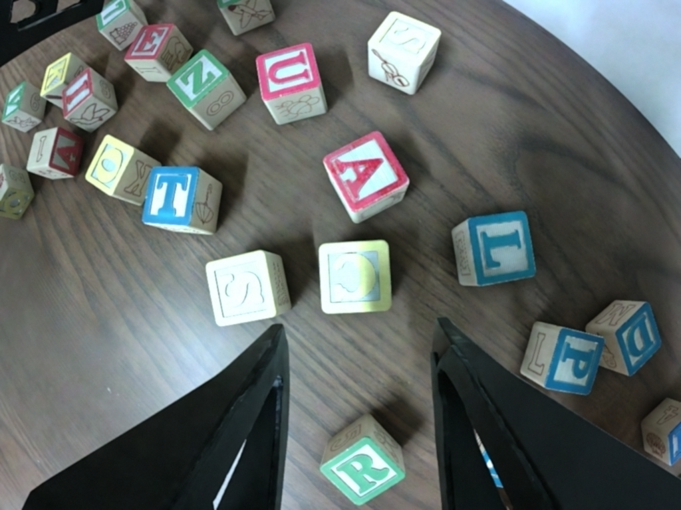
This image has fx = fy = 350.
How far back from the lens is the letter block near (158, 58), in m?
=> approx. 0.17 m
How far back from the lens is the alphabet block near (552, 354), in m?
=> approx. 0.14 m
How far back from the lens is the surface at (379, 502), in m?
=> approx. 0.17 m
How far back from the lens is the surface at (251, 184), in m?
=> approx. 0.19 m
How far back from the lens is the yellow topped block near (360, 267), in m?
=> approx. 0.15 m
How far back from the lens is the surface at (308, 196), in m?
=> approx. 0.18 m
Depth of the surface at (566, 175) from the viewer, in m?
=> approx. 0.17 m
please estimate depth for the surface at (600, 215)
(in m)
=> approx. 0.17 m
